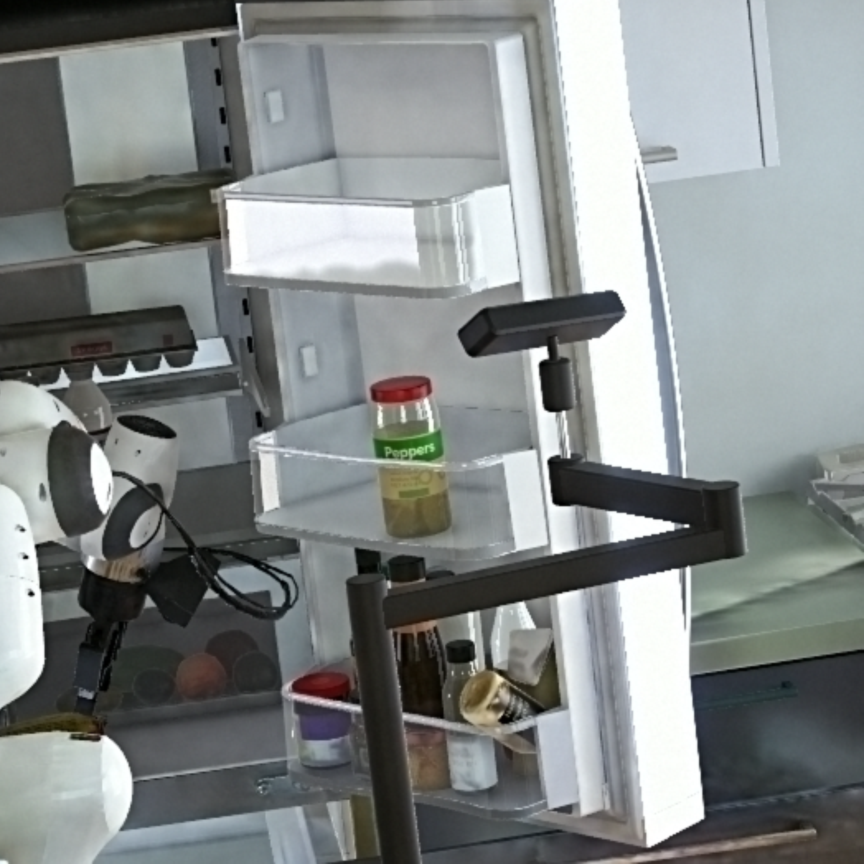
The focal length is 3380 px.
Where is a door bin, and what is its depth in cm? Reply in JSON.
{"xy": [510, 762], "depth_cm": 341.0}
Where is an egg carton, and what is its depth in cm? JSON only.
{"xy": [66, 343], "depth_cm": 414.3}
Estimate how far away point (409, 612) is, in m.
2.822
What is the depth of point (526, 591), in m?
2.851
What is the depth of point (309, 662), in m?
4.008
